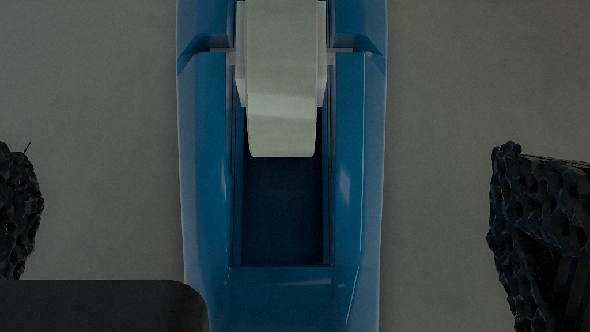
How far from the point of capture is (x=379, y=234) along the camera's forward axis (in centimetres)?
14.5

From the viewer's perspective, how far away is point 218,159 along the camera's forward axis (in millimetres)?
125

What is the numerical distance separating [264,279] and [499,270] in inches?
1.96

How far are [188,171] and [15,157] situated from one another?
0.036 metres

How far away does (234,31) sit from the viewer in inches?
5.40

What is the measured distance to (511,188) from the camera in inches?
4.09

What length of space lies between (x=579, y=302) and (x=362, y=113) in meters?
0.055

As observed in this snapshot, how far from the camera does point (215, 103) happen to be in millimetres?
125

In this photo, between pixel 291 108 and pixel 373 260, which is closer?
pixel 291 108

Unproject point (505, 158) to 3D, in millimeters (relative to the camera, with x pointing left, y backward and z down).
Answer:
(-38, -107, -1)

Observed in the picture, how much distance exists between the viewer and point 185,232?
0.143 meters

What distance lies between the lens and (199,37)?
0.128m

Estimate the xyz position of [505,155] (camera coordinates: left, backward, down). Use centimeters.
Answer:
(-3.8, -10.7, -0.2)

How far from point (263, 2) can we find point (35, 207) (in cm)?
6.0

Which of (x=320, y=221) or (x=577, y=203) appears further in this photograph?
(x=320, y=221)

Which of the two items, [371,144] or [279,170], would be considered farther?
[279,170]

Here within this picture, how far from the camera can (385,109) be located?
141 mm
